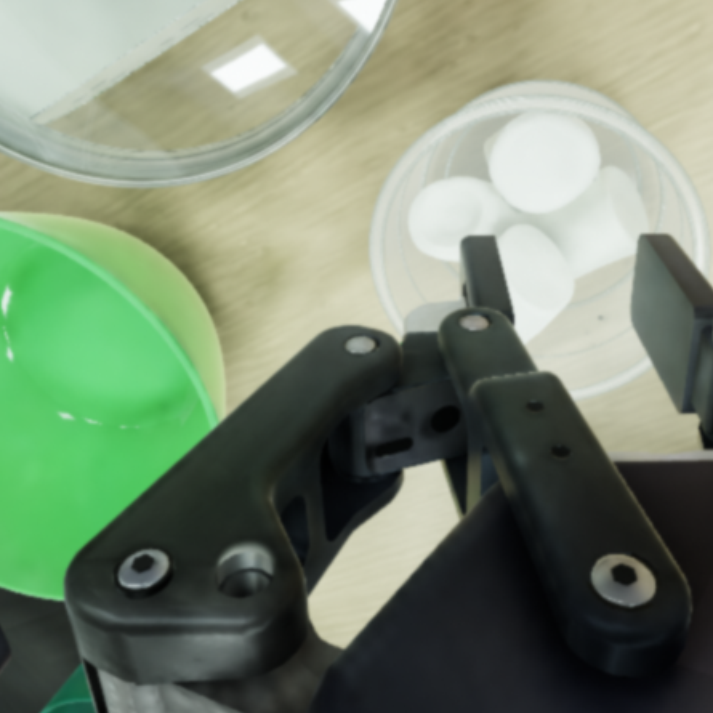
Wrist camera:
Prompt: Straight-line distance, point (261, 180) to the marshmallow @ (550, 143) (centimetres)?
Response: 12.5 centimeters

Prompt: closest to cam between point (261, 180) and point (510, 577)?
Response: point (510, 577)

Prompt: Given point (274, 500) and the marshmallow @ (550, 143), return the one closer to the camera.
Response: point (274, 500)

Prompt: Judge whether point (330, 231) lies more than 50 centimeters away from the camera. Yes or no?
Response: no

